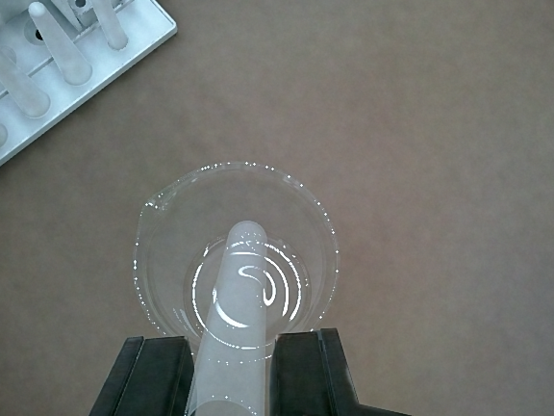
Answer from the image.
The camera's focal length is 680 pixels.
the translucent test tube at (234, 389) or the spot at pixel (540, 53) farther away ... spot at pixel (540, 53)
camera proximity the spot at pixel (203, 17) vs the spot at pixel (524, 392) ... spot at pixel (524, 392)
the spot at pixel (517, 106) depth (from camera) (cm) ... 37.7
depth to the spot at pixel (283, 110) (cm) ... 37.6
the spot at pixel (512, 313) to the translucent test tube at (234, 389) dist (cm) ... 24.4
